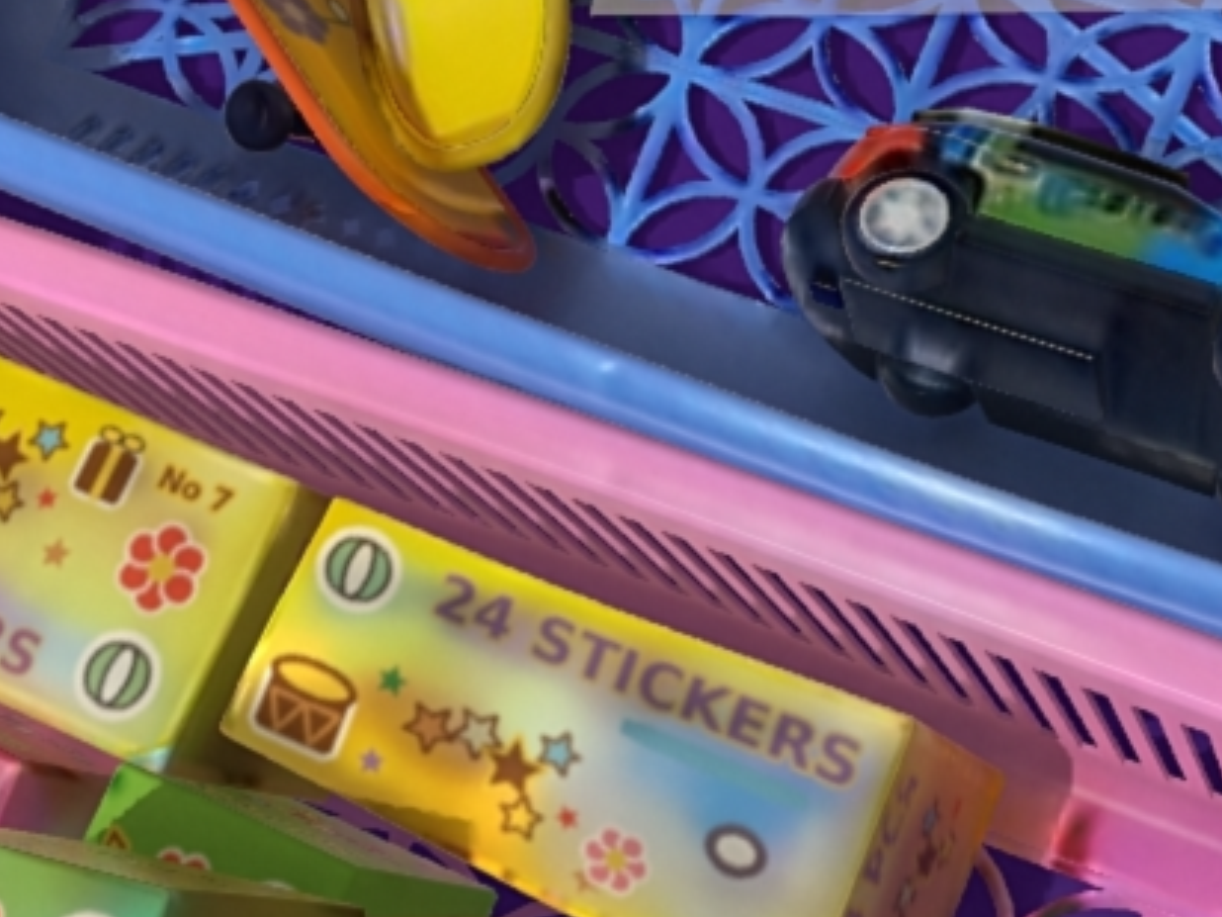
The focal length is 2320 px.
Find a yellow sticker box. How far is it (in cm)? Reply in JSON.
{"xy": [719, 752], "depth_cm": 21.3}
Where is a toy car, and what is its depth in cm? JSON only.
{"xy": [915, 277], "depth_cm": 22.2}
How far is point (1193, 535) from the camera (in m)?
0.239
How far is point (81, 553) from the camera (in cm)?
23.2
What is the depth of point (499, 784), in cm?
21.6
